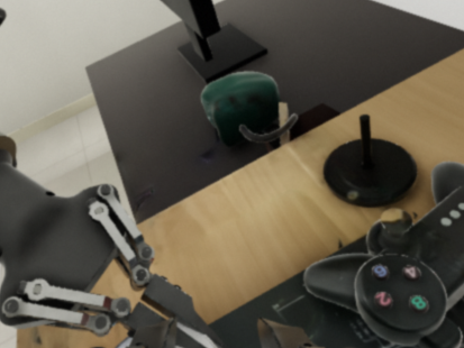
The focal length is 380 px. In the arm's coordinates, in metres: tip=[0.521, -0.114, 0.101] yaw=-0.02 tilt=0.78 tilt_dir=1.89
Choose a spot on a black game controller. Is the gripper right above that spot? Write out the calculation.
Black game controller: at (438, 246)
Spot straight below the gripper: below the image
Gap right in the image ~ 0.132 m
Gap up in the image ~ 0.061 m
Image right, in the arm's axes = (cos(yaw), sin(yaw)) = (cos(-0.02), sin(-0.02)) = (1.000, -0.020)
Image up, in the arm's axes = (-sin(yaw), cos(yaw)) = (0.020, 1.000)
Move = gap right * image right + gap up * image up = 0.132 * (1.000, -0.020) + 0.061 * (0.020, 1.000) = (0.133, 0.058) m
New position = tip + move = (0.521, -0.114) + (0.133, 0.058) = (0.654, -0.056) m
Distance to move = sqrt(0.133**2 + 0.058**2) = 0.145 m
Lined up (within 0.02 m)? 0.145 >= 0.02, so no
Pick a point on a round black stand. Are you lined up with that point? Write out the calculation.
Round black stand: at (388, 168)
Spot straight below the gripper: below the image
Gap right in the image ~ 0.136 m
Gap up in the image ~ 0.163 m
Image right, in the arm's axes = (cos(yaw), sin(yaw)) = (cos(-0.02), sin(-0.02)) = (1.000, -0.020)
Image up, in the arm's axes = (-sin(yaw), cos(yaw)) = (0.020, 1.000)
Move = gap right * image right + gap up * image up = 0.136 * (1.000, -0.020) + 0.163 * (0.020, 1.000) = (0.139, 0.160) m
New position = tip + move = (0.521, -0.114) + (0.139, 0.160) = (0.660, 0.046) m
Distance to move = sqrt(0.139**2 + 0.160**2) = 0.212 m
Lined up (within 0.02 m)? 0.212 >= 0.02, so no
